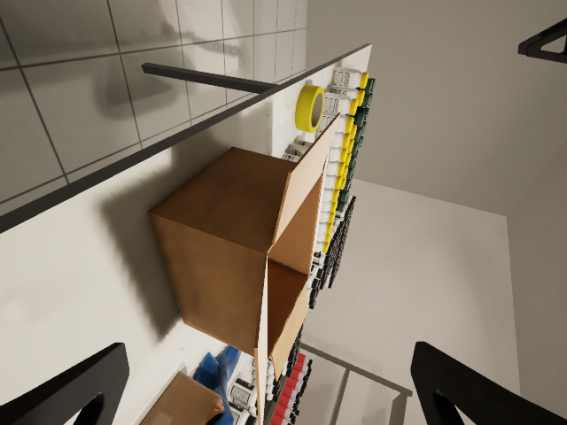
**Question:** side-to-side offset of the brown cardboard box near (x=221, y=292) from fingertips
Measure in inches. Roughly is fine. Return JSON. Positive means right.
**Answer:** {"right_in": -3}

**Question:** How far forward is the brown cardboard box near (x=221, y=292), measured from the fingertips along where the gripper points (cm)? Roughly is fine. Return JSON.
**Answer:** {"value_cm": 24}

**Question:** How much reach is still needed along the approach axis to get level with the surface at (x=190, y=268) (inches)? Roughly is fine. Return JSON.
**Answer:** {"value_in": 10}

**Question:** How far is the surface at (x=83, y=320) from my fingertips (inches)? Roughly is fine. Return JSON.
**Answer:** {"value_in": 11}

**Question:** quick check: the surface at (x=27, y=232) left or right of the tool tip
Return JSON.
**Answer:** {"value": "left"}

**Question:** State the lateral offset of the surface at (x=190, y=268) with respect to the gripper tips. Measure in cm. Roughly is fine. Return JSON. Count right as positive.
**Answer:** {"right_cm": -11}

